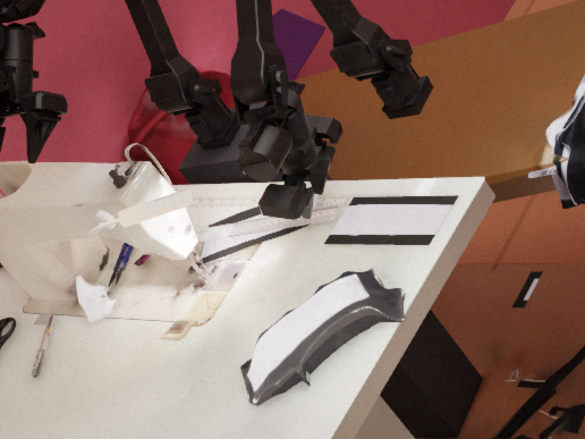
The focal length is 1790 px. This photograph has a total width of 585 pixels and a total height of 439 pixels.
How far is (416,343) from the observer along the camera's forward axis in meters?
3.25

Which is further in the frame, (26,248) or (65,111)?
(26,248)

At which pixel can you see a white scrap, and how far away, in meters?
[95, 300], 2.830 meters

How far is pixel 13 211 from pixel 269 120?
0.51 metres

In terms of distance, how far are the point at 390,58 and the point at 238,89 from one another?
29.0 centimetres

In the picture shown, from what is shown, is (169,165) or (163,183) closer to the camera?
(163,183)

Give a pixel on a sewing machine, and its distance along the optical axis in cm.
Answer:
[51,231], 274.6 cm

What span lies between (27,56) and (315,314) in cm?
62.2

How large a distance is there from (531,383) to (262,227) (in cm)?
80.7

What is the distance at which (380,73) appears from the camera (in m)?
2.70

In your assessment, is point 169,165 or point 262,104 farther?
point 169,165

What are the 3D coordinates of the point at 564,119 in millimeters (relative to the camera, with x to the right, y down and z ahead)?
(447, -164, 2938)

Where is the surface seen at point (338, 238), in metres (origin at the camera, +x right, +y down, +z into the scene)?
(0.067, 0.028, 2.595)

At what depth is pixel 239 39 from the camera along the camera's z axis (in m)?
2.49

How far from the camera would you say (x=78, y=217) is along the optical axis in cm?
266.3

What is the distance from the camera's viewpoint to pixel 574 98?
2964 millimetres

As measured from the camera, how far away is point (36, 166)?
2.81m

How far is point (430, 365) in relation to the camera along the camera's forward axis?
3271 millimetres

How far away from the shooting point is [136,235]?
262.7cm
